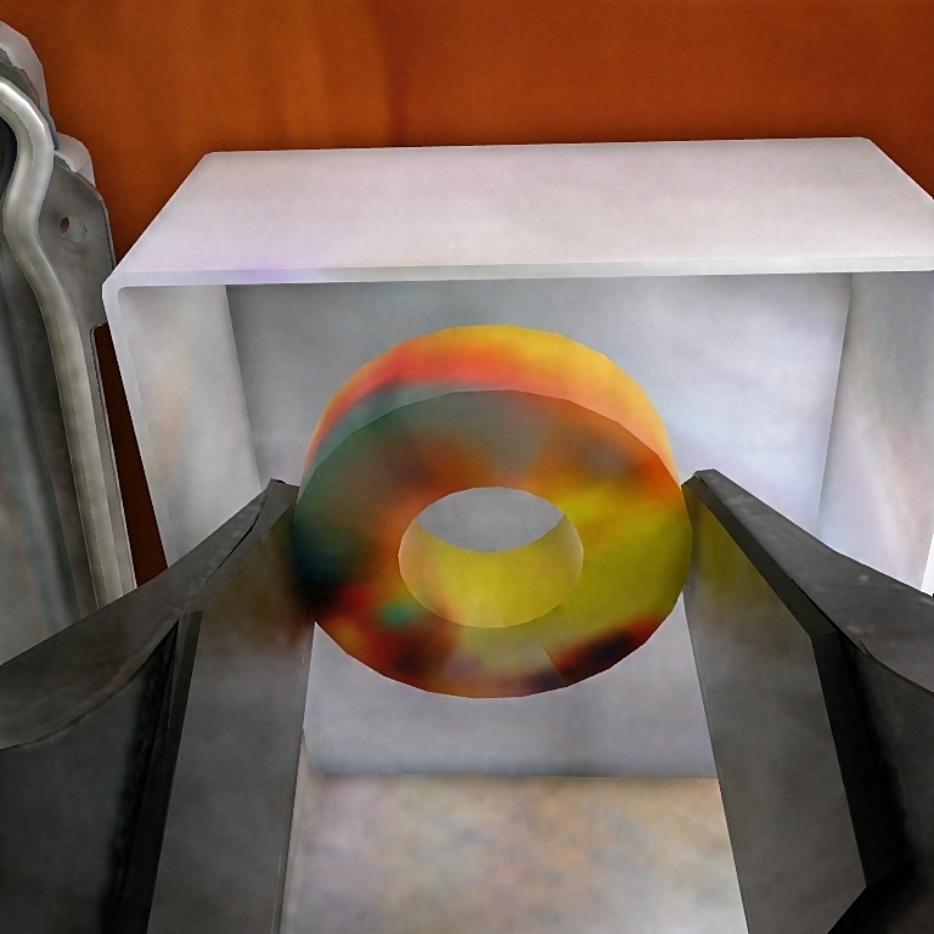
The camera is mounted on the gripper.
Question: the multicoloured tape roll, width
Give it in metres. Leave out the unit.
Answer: 0.049

